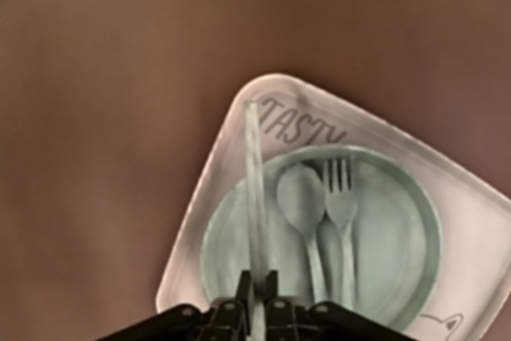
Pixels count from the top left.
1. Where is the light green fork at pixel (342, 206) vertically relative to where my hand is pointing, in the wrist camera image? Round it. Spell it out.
Four centimetres up
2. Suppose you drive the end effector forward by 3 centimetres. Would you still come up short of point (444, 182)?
Yes
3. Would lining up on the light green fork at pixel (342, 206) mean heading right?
Yes
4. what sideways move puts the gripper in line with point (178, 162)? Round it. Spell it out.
Seven centimetres to the left
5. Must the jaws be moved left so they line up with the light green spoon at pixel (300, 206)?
No
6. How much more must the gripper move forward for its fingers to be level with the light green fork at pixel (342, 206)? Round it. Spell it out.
Four centimetres
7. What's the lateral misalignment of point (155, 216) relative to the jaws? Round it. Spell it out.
Nine centimetres to the left
